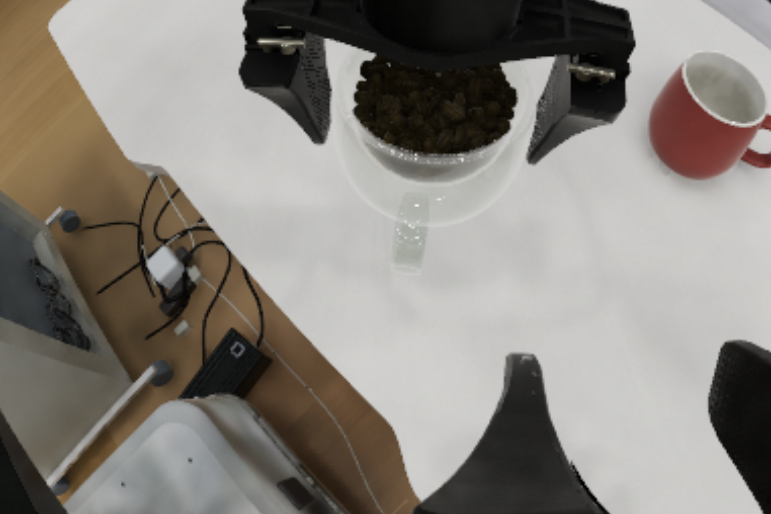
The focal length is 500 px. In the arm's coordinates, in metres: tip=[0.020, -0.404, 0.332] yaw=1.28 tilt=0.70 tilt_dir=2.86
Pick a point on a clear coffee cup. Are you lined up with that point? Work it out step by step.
Clear coffee cup: pixel (436, 197)
Going straight down, the gripper lands at: (510, 422)
Gap right in the picture ~ -0.049 m
Gap up in the picture ~ 0.088 m
Picture right, in the arm's axes = (cos(yaw), sin(yaw)) = (cos(1.28), sin(1.28)) = (0.287, 0.958)
Picture up, in the arm's axes = (-sin(yaw), cos(yaw)) = (-0.958, 0.287)
Move = gap right * picture right + gap up * picture up = -0.049 * (0.287, 0.958) + 0.088 * (-0.958, 0.287) = (-0.098, -0.022) m
Goal = tip + move = (0.020, -0.404) + (-0.098, -0.022) = (-0.078, -0.426) m
Distance to move = sqrt((-0.098)**2 + (-0.022)**2) = 0.100 m
Lined up (within 0.02 m)? 0.100 >= 0.02, so no
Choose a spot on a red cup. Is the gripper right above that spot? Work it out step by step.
Red cup: pixel (709, 94)
Going straight down, the gripper lands at: (510, 422)
Gap right in the picture ~ 0.202 m
Gap up in the picture ~ 0.274 m
Picture right, in the arm's axes = (cos(yaw), sin(yaw)) = (cos(1.28), sin(1.28)) = (0.287, 0.958)
Picture up, in the arm's axes = (-sin(yaw), cos(yaw)) = (-0.958, 0.287)
Move = gap right * picture right + gap up * picture up = 0.202 * (0.287, 0.958) + 0.274 * (-0.958, 0.287) = (-0.205, 0.272) m
Goal = tip + move = (0.020, -0.404) + (-0.205, 0.272) = (-0.185, -0.132) m
Distance to move = sqrt((-0.205)**2 + 0.272**2) = 0.341 m
Lined up (within 0.02 m)? 0.341 >= 0.02, so no
